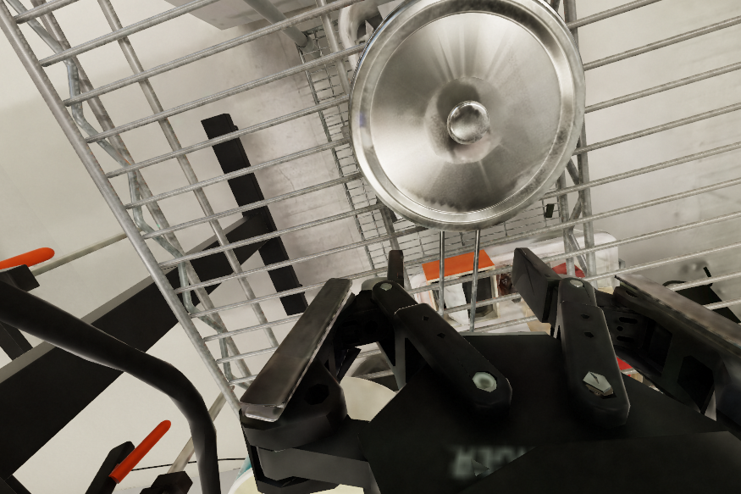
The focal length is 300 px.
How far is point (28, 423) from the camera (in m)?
0.30
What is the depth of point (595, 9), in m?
0.74
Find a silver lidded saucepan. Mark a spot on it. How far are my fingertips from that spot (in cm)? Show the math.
Where the fingertips would meet: pixel (456, 261), depth ≈ 17.0 cm
Silver lidded saucepan: pixel (459, 62), depth ≈ 11.9 cm
Ahead = object depth − fingertip depth = 11.9 − 17.0 = -5.1 cm
Right of the fingertips ≈ -1.0 cm
Down from the fingertips ≈ -8.5 cm
Total distance = √(ahead² + right² + down²) = √((-5.1)² + (-1.0)² + (-8.5)²) = 10.0 cm
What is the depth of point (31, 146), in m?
0.89
